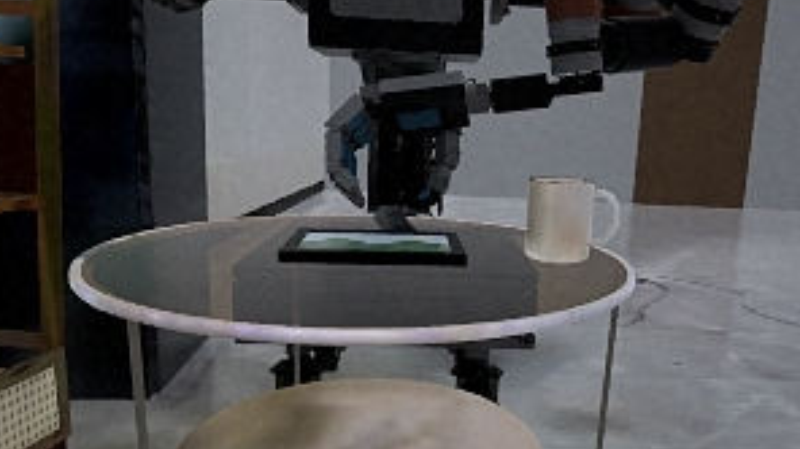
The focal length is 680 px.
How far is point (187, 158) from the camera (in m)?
1.591
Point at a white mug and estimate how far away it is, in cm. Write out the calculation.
Pixel: (550, 215)
Opposite edges: (527, 219), (618, 219)
Apparent span = 618 - 527 = 91 px
Actual span ≈ 10.6 cm
Depth = focal length * actual span / apparent span = 680 * 10.6 / 91 = 79.2 cm
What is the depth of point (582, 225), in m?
0.791
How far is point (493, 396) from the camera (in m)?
1.282
